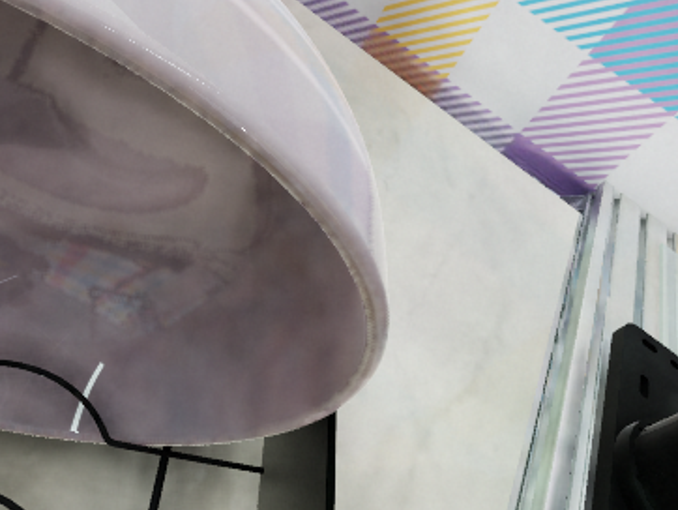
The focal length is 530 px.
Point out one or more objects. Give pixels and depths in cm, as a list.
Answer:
- black dish rack (298, 495): 14.1 cm

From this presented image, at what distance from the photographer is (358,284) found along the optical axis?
0.08 m

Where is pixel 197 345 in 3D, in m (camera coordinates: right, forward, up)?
(-0.045, 0.168, -0.029)

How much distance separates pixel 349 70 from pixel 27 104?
0.30m

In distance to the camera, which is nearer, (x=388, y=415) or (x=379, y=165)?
(x=388, y=415)

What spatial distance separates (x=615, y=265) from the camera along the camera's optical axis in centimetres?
40.8

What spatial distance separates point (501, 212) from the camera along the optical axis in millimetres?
379

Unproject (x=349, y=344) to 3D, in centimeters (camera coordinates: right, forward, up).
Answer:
(0.2, 11.7, -1.9)

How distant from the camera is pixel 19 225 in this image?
0.16 meters

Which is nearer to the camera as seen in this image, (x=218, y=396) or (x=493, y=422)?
(x=218, y=396)

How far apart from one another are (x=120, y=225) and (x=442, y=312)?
181mm

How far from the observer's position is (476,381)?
27.1 centimetres

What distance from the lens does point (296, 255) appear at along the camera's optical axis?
148 mm

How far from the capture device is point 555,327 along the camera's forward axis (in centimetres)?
36.0

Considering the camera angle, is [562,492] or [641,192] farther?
[641,192]

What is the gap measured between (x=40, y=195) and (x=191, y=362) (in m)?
0.07

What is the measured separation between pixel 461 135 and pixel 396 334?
217 millimetres

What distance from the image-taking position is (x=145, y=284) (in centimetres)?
17.5
